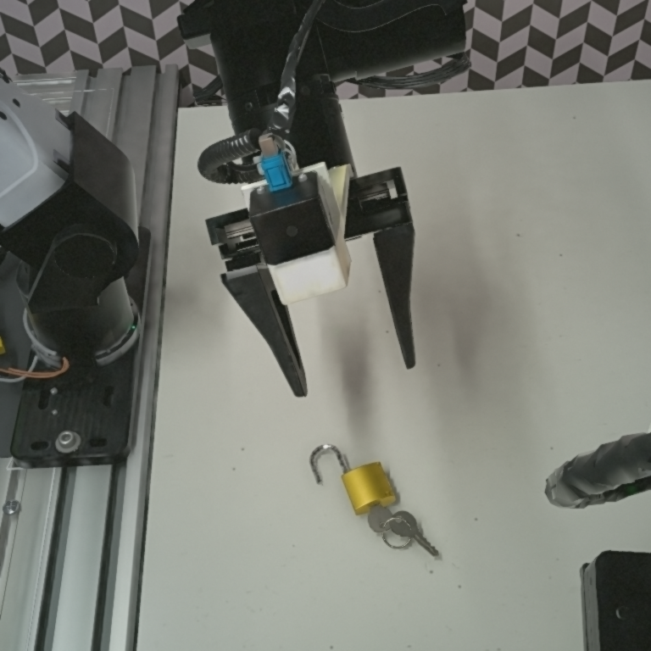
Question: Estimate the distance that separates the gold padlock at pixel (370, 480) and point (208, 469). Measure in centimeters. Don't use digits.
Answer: Ten centimetres.

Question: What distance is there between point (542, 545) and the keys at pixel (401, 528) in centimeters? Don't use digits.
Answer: Eight centimetres.

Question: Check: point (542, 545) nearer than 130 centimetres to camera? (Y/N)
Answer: Y.

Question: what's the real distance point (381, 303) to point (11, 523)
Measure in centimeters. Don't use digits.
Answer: Twenty-seven centimetres.

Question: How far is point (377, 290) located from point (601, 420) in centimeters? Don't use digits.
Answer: Seventeen centimetres.

